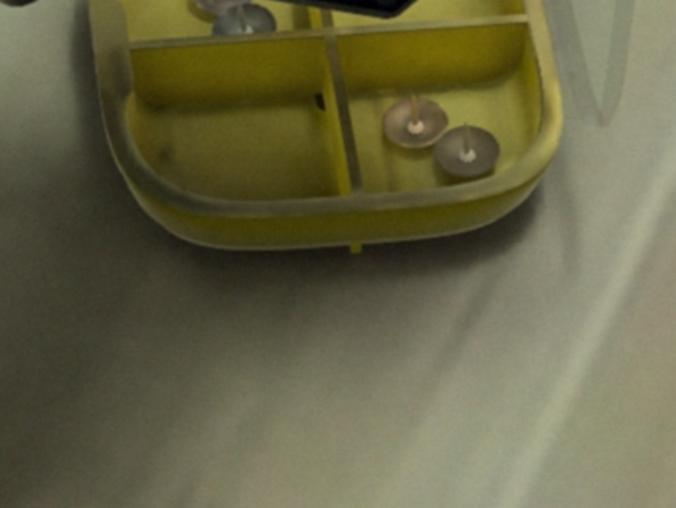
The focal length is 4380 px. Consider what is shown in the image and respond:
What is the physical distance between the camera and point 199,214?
0.649 metres

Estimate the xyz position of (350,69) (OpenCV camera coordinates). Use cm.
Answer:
(0.2, -2.9, 68.1)

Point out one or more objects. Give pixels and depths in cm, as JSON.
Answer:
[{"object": "grey-brown thumbtack", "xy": [477, 142], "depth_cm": 67.5}]

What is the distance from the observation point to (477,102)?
0.684 meters

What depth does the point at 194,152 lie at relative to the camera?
67.5 centimetres

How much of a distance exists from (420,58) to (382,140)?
0.015 metres

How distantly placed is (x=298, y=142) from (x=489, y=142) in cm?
3.0

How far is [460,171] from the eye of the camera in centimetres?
67.1

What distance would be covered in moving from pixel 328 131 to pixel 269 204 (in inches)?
1.26

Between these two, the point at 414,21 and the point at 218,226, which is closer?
the point at 218,226

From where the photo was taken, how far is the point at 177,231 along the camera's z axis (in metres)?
0.657

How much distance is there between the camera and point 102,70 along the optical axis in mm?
668

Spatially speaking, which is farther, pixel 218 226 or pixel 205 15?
pixel 205 15

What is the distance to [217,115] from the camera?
68.0 centimetres

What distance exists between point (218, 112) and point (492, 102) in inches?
1.68

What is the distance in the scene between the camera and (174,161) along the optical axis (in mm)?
674

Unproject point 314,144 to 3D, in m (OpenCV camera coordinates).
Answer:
(-0.004, -0.017, 0.677)
